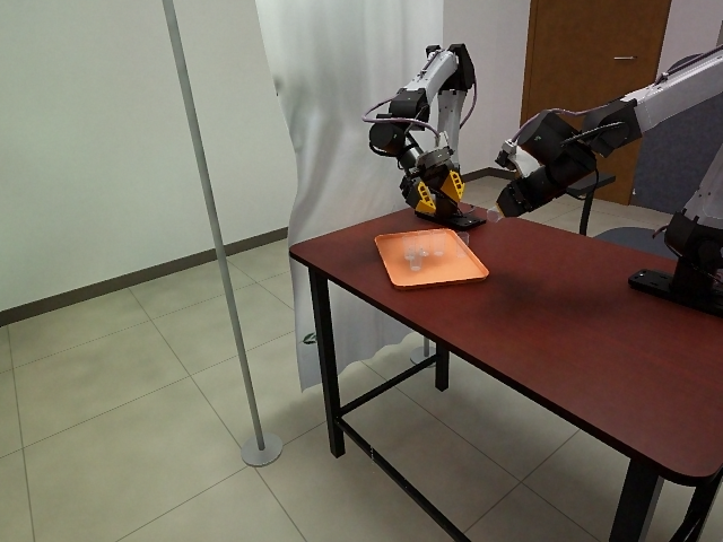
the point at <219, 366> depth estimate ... 200 cm
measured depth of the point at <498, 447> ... 152 cm
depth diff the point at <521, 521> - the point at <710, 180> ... 51 cm
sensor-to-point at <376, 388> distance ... 156 cm
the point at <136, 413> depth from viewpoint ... 177 cm
